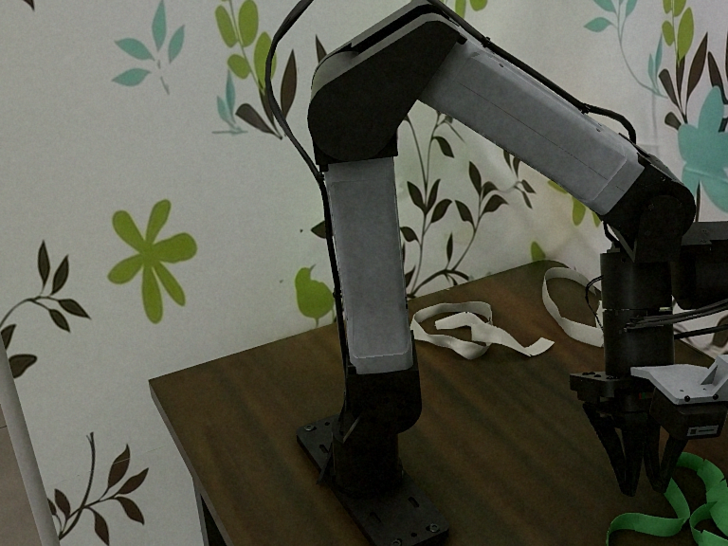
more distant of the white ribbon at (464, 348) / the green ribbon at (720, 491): the white ribbon
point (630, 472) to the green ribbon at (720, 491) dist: 13 cm
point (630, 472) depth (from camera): 69 cm
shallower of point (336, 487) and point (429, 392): point (336, 487)
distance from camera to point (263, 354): 103 cm
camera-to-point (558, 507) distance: 78 cm
